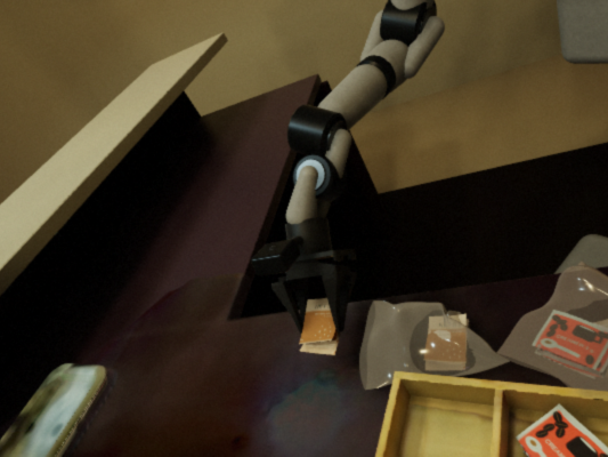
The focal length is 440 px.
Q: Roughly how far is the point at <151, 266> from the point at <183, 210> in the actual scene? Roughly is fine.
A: Approx. 8 inches
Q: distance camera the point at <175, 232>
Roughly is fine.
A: Approx. 44 inches
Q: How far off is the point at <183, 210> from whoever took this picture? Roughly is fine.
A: Approx. 47 inches
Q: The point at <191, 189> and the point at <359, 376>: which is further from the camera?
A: The point at <191, 189>
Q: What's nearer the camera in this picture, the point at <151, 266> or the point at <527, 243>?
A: The point at <151, 266>
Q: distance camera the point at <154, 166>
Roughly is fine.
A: Approx. 58 inches
